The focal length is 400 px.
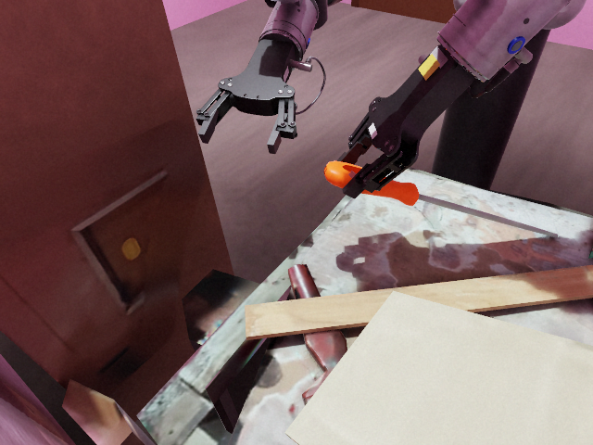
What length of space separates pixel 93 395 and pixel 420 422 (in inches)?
31.28

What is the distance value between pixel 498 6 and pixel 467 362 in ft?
0.829

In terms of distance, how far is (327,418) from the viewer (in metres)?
0.177

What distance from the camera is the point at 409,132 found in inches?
13.64

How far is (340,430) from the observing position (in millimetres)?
169

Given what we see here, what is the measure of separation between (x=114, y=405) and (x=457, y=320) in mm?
762

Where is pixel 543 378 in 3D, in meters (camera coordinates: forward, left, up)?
(0.155, -0.096, -0.061)

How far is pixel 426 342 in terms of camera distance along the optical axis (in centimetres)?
19.1

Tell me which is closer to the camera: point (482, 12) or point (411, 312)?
point (411, 312)

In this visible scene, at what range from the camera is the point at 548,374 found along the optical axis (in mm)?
156

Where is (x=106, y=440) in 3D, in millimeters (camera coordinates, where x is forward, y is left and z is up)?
(710, 340, -390)

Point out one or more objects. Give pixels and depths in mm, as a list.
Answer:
- long wooden batten (525,292): 421 mm

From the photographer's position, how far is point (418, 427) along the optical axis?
158 mm

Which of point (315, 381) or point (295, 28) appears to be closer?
point (315, 381)

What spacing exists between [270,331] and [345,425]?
23.0 cm

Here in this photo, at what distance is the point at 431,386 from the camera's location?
171 millimetres

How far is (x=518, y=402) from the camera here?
0.495 ft

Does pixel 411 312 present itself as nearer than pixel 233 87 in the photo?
Yes
